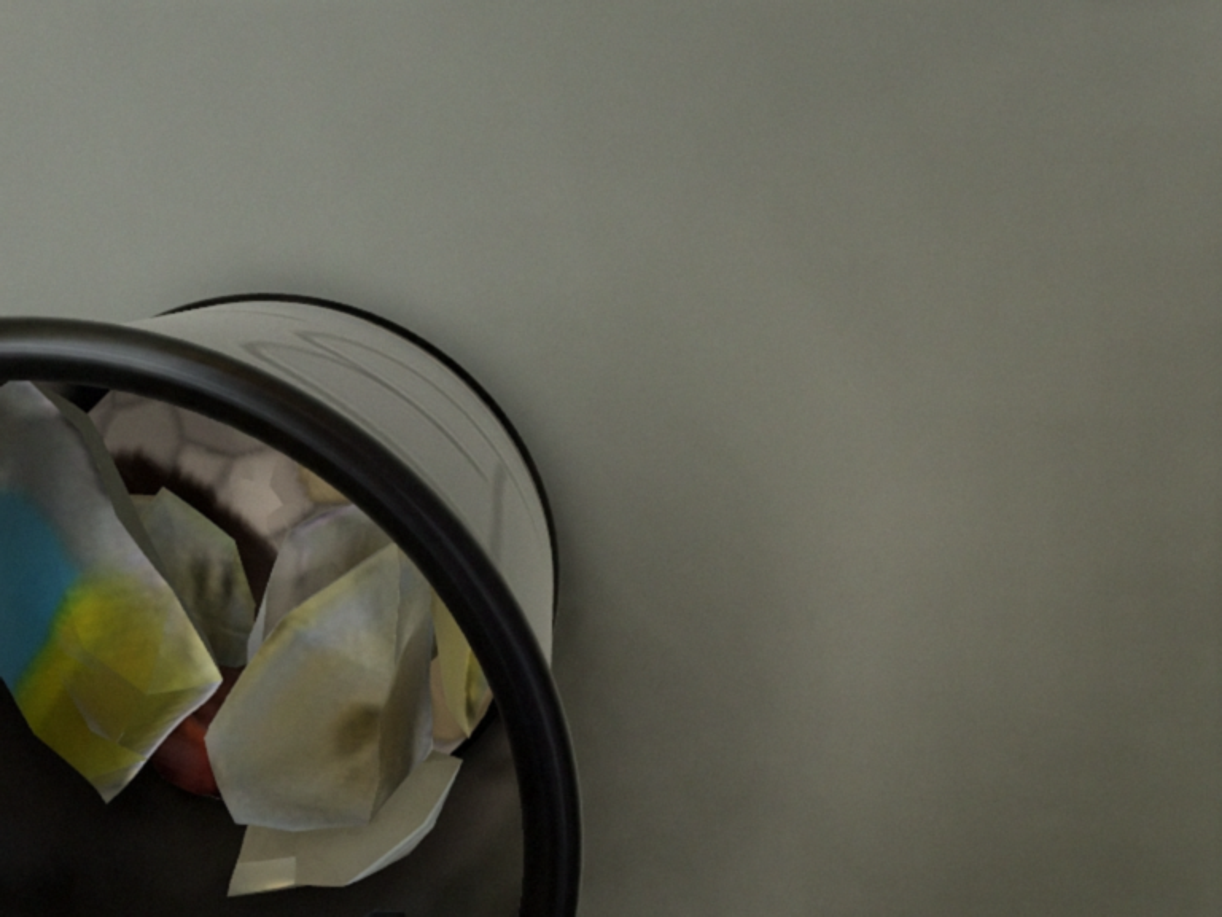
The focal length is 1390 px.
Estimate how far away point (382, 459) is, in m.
0.11
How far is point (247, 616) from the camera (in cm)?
18.4
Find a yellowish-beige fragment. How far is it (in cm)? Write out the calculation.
Position in the image: (338, 729)
Endpoints: (236, 823), (431, 598)
Size in pixels = sqrt((431 - 236)**2 + (823 - 598)**2) = 298 px
Physical size ~ 3.7 cm
Distance from the camera = focal length * physical size / size in pixels = 1390 * 3.7 / 298 = 17.3 cm
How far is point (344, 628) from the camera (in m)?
0.17
